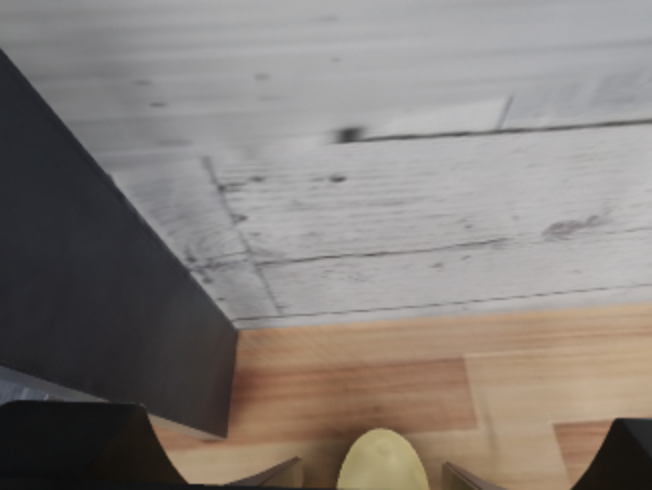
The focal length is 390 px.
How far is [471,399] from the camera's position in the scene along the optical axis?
16.3 cm

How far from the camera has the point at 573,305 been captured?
178mm

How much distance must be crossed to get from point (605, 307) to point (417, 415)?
10.6cm

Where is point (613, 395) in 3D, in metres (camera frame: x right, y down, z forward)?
(0.126, 0.066, 0.157)

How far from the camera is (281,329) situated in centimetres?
18.9

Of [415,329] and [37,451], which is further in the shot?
[415,329]

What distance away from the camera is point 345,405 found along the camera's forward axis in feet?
0.553

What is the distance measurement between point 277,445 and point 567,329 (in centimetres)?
14.0

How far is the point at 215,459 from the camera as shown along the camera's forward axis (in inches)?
6.48

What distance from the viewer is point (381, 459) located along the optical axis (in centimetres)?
13.3

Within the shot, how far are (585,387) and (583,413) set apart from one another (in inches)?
0.44

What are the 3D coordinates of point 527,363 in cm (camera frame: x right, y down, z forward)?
(9.3, 5.5, 16.8)

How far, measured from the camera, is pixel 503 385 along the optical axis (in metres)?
0.164

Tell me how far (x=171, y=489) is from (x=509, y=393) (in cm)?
16.1

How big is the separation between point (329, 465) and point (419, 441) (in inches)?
1.47

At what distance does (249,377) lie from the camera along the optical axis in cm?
17.9

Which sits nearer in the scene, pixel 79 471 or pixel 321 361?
pixel 79 471

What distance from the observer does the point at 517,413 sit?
0.519 feet

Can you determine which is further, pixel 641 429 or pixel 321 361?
pixel 321 361

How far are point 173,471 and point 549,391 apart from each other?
159mm

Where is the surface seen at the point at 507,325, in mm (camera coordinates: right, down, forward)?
(89, 40, 177)
